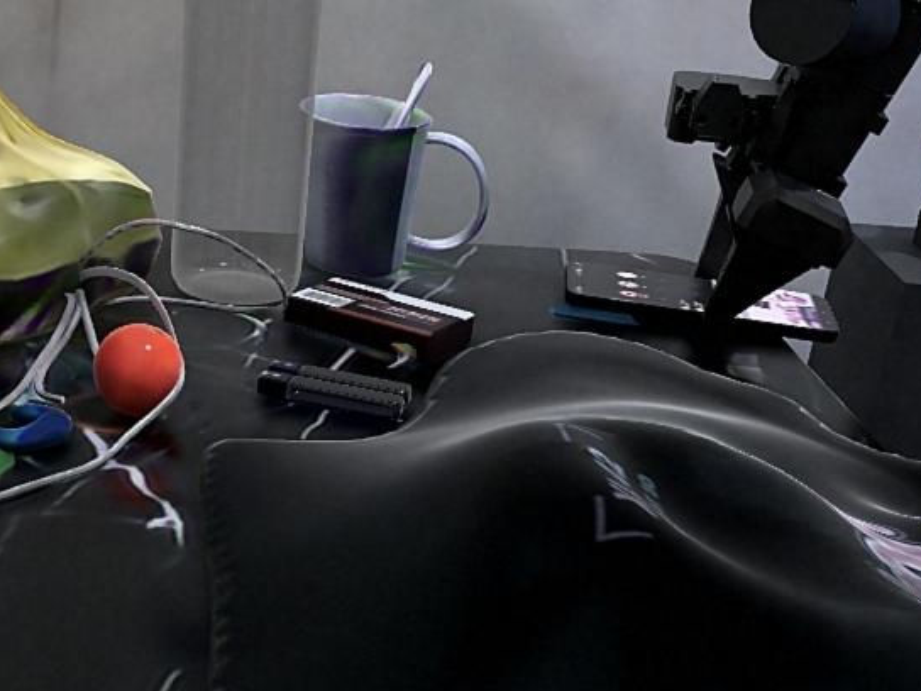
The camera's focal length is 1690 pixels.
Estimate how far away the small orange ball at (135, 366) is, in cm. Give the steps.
Physical size: about 4.4 cm
Opposite edges: (103, 399), (167, 335)
Apparent size = sqrt((167 - 103)^2 + (399 - 335)^2) = 91 px
Depth = focal length * physical size / apparent size = 1690 * 4.4 / 91 = 81.7 cm
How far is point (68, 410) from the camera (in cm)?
84.3
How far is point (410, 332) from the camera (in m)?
0.93
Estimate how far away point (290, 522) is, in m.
0.70
